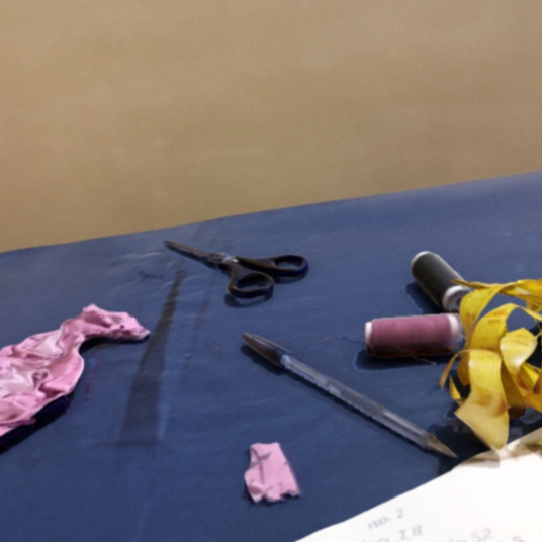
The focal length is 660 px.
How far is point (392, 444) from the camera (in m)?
0.327
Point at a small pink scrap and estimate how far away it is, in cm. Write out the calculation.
Position in the image: (263, 481)
Opposite edges: (245, 480), (291, 465)
Size in pixels = √((291 − 245)² + (480 − 465)²) = 48 px
Real size ≈ 2.3 cm
Depth = focal length × real size / size in pixels = 660 × 2.3 / 48 = 31.6 cm
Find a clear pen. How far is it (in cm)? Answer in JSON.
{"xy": [293, 364], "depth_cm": 38.3}
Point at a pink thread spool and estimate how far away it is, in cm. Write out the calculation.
Position in the image: (450, 341)
Opposite edges: (414, 316), (416, 355)
Size in pixels = √((416 − 414)² + (355 − 316)²) = 39 px
Real size ≈ 2.2 cm
Depth = focal length × real size / size in pixels = 660 × 2.2 / 39 = 37.2 cm
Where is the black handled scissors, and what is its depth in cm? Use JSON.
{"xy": [269, 268], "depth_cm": 48.5}
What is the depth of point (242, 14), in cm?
82.2
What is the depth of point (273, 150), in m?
0.905
